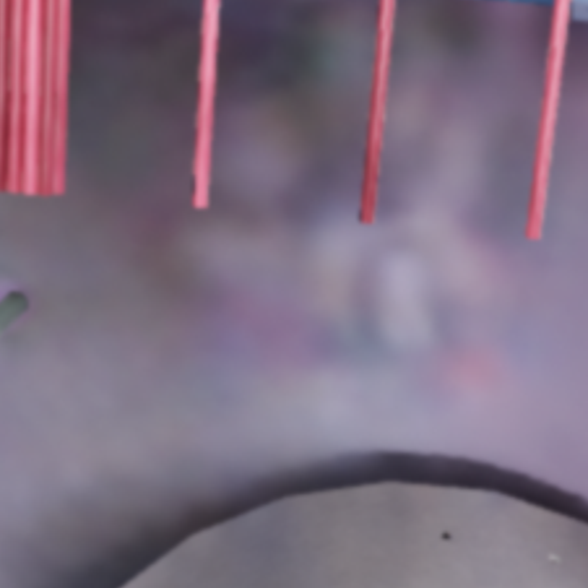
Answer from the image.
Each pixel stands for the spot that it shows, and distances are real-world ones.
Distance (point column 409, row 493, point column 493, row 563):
91 mm.
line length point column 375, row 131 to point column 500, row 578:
418 mm.
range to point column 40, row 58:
291 mm.
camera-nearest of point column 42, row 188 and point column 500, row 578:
Point column 42, row 188.
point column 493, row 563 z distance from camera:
669 mm.
